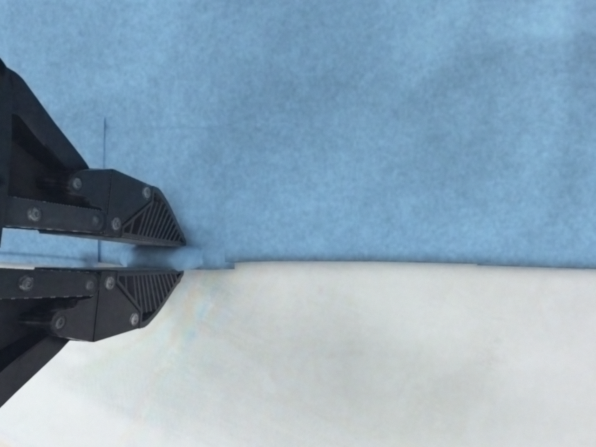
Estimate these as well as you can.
> So how far away from us is the point at <349, 274> in this picture, in centimeters? Roughly is fine.
~20 cm
> the depth at the point at <50, 246>, in centimeters? Roughly is fine.
~21 cm
> Which is closest to the camera between the point at <30, 335> and the point at <518, 40>?
The point at <30, 335>
> What is the true 3D distance from the point at <279, 200> to the point at <315, 138>, in centimeters? Roughly is fine.
~4 cm
